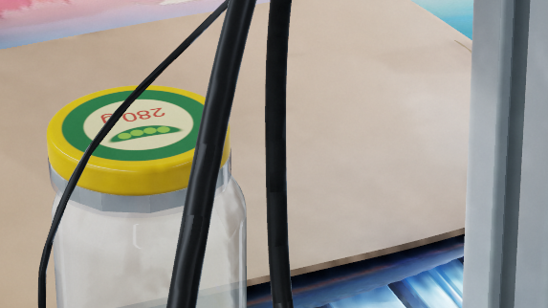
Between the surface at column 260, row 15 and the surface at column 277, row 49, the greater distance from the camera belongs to the surface at column 260, row 15.
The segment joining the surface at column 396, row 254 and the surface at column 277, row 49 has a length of 374 mm.
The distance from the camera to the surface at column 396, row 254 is 835 mm.
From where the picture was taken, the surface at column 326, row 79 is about 981 mm away.
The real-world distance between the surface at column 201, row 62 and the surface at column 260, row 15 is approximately 77 mm.
